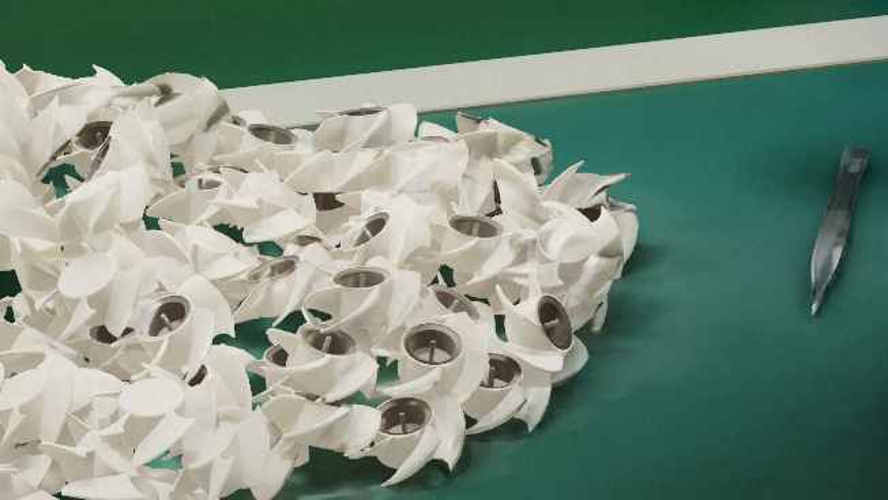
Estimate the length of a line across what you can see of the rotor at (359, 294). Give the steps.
Real size ~ 4.1 cm
Opposite edges: (310, 294), (419, 296)
Apparent size = sqrt((419 - 310)**2 + (296 - 294)**2) = 109 px
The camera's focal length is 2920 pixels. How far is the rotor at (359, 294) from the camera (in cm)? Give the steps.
Depth = focal length * real size / apparent size = 2920 * 4.1 / 109 = 109.8 cm
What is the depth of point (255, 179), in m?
1.188
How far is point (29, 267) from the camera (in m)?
1.129
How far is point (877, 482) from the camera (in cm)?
108.9
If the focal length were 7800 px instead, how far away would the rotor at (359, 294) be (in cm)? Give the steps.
Depth = focal length * real size / apparent size = 7800 * 4.1 / 109 = 293.4 cm
